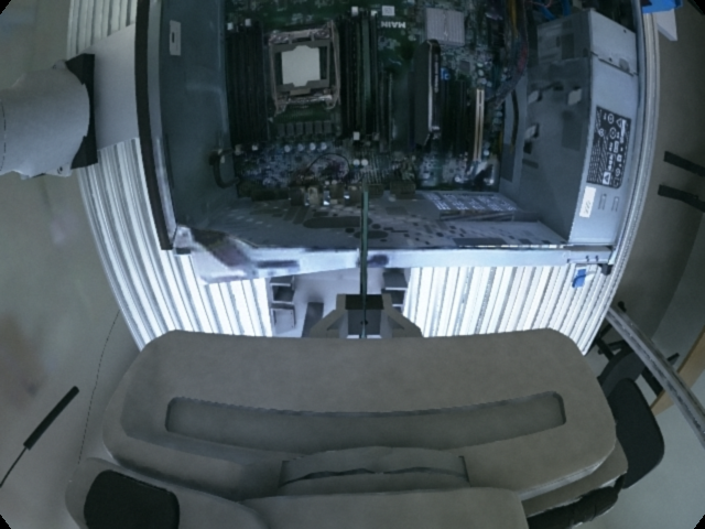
What's the distance to pixel (570, 459) from the camera position? Measure in centimeters. Round it. Reply in plain English.
It's roughly 6 centimetres from the lens.

Is pixel (416, 432) more than 4 centimetres from where the picture was taken?
Yes

What's the z-distance of the memory module at (365, 248) from the camera? Measure in centimeters. Round it. Reply in plain English.
The memory module at (365, 248) sits about 15 centimetres away.

Please compare pixel (563, 467) and the silver processor chip at (302, 60) and say which is nearer to the camera. Reply in plain English.
Pixel (563, 467) is closest.

Between pixel (525, 95) and pixel (295, 396), which is further from where the shot was taken? Reply in plain English.
Pixel (525, 95).

what is distance of pixel (617, 231) to the camera
Measure in centimeters. Round it. Reply in plain English.
The depth is 21 centimetres.

